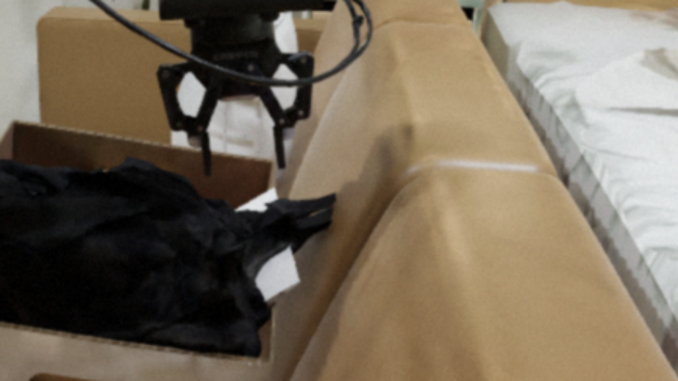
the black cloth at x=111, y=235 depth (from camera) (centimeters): 98.5
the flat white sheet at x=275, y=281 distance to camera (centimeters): 104.6
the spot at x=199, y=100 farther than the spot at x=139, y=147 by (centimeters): 35.1
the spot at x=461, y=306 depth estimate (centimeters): 70.1
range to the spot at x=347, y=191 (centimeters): 108.6
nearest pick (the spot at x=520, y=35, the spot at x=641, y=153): spot at x=641, y=153
